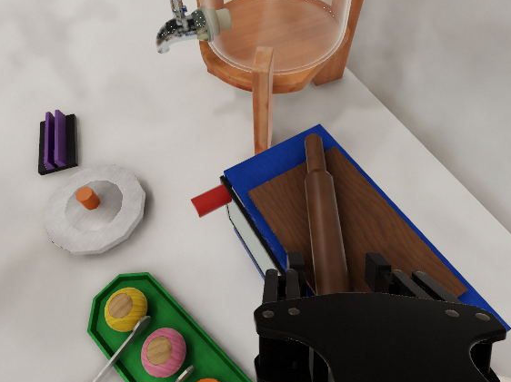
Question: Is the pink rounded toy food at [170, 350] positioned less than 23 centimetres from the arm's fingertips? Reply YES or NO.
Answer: YES

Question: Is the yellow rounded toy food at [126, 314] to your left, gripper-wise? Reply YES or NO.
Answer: YES

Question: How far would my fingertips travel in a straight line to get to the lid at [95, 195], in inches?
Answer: I'd put it at 9.8 inches.

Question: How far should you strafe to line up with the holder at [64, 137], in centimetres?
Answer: Looks like 28.7 centimetres to the left.

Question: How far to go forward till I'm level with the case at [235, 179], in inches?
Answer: Roughly 2.4 inches.

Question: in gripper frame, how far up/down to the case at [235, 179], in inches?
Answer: Move 1.6 inches up.

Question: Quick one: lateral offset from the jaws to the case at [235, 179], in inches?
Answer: From here, 2.4 inches to the left.

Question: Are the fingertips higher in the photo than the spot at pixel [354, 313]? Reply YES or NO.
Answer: YES.

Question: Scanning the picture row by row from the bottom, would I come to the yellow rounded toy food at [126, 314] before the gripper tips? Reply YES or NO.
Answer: YES.

